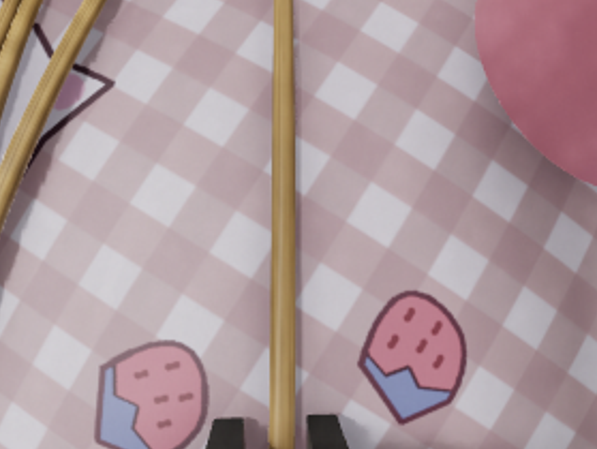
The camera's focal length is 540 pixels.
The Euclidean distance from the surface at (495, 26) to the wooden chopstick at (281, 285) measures 89 mm.
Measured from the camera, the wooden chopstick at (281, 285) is 128 mm away.
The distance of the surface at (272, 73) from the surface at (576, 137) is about 80 mm.
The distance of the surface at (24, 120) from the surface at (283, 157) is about 68 mm.
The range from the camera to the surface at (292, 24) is 142 mm.
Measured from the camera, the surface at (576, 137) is 126 mm away.
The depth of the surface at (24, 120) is 128 mm.
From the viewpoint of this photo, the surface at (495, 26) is 133 mm away.
